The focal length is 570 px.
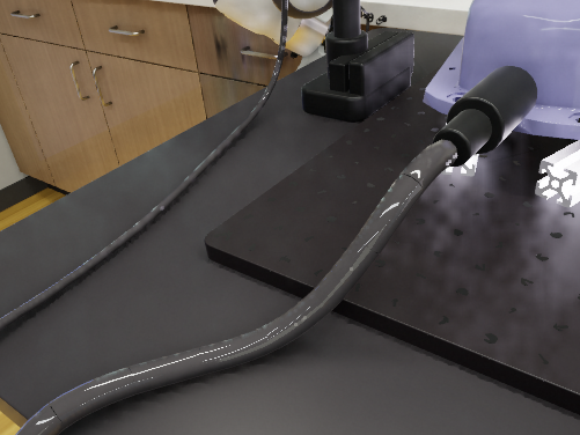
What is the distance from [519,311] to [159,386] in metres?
0.19

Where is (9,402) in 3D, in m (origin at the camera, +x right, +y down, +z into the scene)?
(-0.143, 0.094, 0.285)

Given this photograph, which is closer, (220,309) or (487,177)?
(220,309)

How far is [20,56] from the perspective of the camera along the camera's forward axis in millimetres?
1816

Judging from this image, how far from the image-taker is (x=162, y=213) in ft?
1.40

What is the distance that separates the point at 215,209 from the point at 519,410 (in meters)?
0.25

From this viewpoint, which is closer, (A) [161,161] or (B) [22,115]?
(A) [161,161]

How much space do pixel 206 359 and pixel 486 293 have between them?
0.15 m

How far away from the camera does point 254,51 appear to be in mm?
1224

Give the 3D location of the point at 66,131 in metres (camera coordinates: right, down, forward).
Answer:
(-0.721, -0.275, 1.873)

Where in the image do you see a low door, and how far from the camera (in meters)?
(64, 135), 1.898 meters

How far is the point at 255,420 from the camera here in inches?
10.28

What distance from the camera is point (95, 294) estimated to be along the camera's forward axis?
13.88 inches

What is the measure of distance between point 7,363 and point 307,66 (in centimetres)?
47.8

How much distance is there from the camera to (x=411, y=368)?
279 mm

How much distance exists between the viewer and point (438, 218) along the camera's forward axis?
366 mm

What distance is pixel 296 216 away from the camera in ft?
1.25

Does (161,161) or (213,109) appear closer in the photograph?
(161,161)
